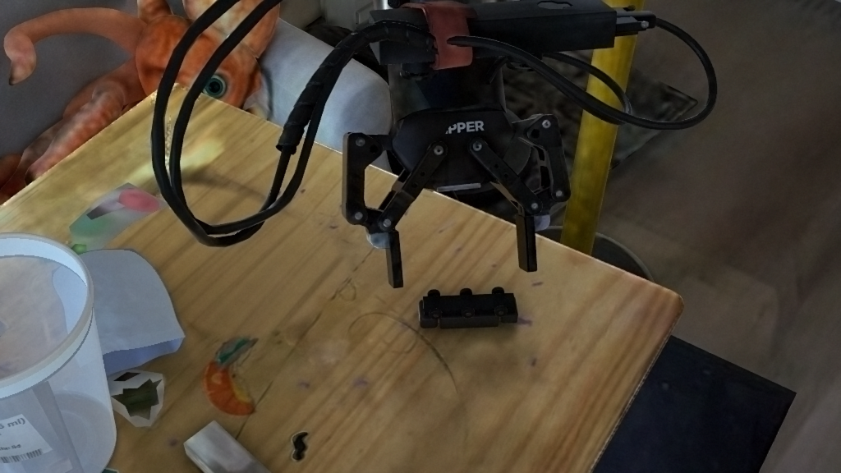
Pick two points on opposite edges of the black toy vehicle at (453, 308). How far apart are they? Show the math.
Physical size: about 6.9 cm
Opposite edges: (418, 310), (516, 306)
Size in pixels = sqrt((516 - 418)^2 + (310 - 306)^2) = 98 px
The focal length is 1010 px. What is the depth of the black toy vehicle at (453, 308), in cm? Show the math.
Depth = focal length * physical size / size in pixels = 1010 * 6.9 / 98 = 71.1 cm
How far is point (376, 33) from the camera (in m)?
0.539
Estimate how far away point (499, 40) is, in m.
0.562
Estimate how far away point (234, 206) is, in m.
0.805
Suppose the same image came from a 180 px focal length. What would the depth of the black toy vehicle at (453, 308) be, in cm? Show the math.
Depth = focal length * physical size / size in pixels = 180 * 6.9 / 98 = 12.7 cm
